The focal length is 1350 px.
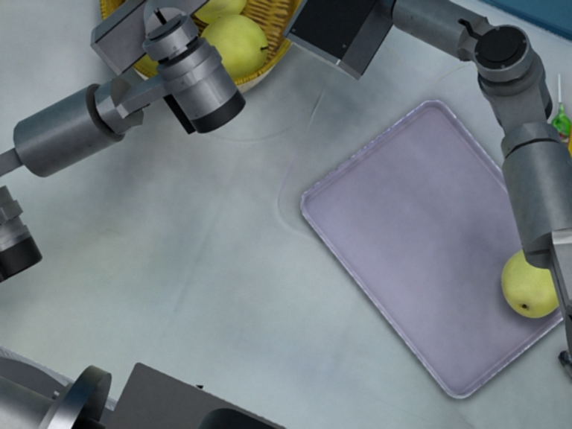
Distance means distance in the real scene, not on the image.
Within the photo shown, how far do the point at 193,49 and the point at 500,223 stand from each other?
51.2 centimetres

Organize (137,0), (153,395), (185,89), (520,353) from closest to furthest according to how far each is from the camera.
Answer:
(153,395), (185,89), (137,0), (520,353)

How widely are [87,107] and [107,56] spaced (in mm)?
123

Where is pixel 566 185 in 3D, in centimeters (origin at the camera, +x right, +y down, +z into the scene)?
(23.1, -2.4, 110.8)

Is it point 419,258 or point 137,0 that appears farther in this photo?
point 419,258

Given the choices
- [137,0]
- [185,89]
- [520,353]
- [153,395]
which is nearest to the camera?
[153,395]

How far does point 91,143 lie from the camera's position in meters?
1.260

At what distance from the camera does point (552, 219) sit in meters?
1.088

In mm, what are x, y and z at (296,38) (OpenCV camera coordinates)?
(10, -168, 1287)

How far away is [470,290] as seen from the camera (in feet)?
5.075

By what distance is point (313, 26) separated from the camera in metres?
1.280

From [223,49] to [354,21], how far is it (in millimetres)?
295

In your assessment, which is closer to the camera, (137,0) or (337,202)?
(137,0)

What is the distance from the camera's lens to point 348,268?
154.7 centimetres

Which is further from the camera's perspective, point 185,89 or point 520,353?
point 520,353

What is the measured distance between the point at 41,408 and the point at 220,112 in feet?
1.105

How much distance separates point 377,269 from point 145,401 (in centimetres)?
62.6

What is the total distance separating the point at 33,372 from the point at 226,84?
1.154m

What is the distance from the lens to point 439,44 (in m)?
1.212

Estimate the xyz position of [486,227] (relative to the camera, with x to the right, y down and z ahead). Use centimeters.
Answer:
(23.3, 1.5, 156.4)

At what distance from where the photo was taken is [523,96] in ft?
3.904

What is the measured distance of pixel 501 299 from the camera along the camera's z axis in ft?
5.072

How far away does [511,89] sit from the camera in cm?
118.7
